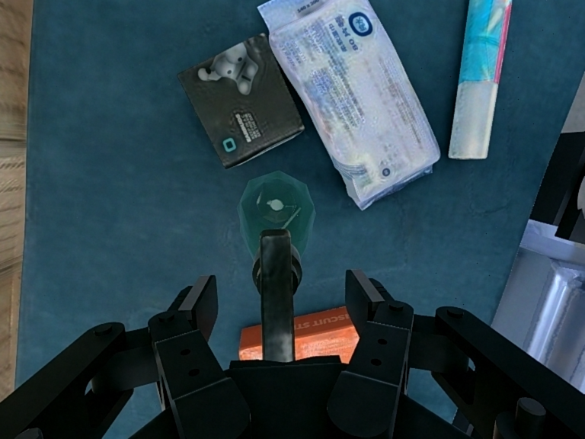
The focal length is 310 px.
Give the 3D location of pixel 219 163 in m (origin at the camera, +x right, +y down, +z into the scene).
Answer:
(-0.098, -0.076, 0.418)

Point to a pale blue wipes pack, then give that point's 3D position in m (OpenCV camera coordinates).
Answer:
(374, 116), at (0.089, -0.112, 0.336)

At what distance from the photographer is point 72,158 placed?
1.335 ft

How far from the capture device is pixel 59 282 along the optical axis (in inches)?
17.38

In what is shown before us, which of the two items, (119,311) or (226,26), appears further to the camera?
(119,311)

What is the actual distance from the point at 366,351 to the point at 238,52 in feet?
1.061

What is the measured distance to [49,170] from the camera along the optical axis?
16.09 inches

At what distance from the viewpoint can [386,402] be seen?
60 mm

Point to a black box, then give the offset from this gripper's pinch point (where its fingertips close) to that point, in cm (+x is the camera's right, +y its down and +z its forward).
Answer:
(222, 92), offset (-6.9, -16.9, 17.1)

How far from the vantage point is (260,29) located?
15.20 inches

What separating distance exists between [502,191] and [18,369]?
2.504ft

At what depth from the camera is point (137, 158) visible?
1.349ft

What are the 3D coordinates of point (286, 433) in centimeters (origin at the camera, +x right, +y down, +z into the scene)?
(-0.1, 4.4, 6.3)

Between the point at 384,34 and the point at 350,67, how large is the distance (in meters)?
0.049

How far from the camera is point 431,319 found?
0.112 m

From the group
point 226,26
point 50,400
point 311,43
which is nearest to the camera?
point 50,400

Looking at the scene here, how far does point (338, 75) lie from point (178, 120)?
21.3 centimetres

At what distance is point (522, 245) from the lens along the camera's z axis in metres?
0.620

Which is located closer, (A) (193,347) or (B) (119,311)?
(A) (193,347)
